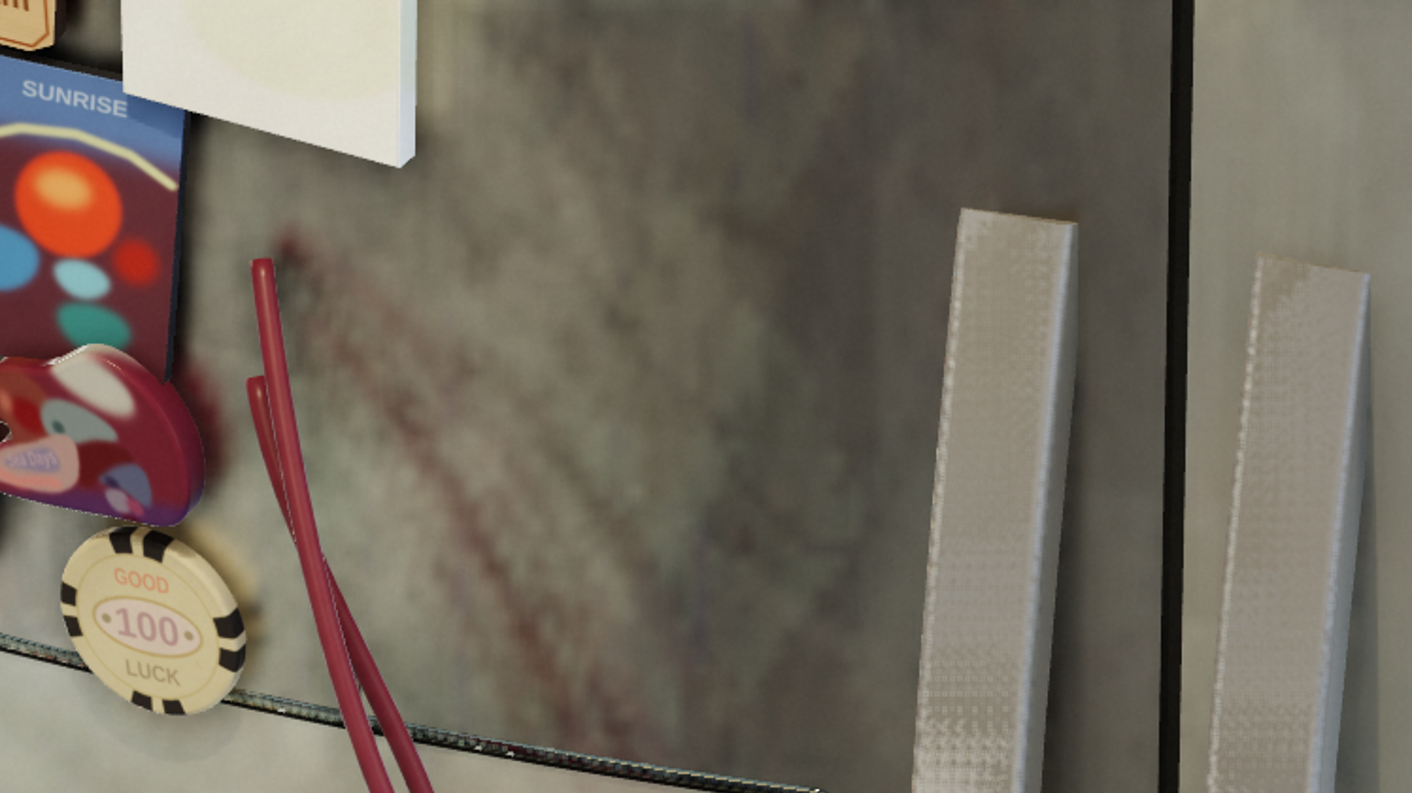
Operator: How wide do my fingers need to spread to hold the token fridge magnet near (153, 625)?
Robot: around 0.06 metres
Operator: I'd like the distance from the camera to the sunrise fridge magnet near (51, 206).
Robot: around 2.53 metres
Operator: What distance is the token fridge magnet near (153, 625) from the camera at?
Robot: around 2.59 metres
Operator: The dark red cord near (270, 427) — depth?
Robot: around 2.52 metres
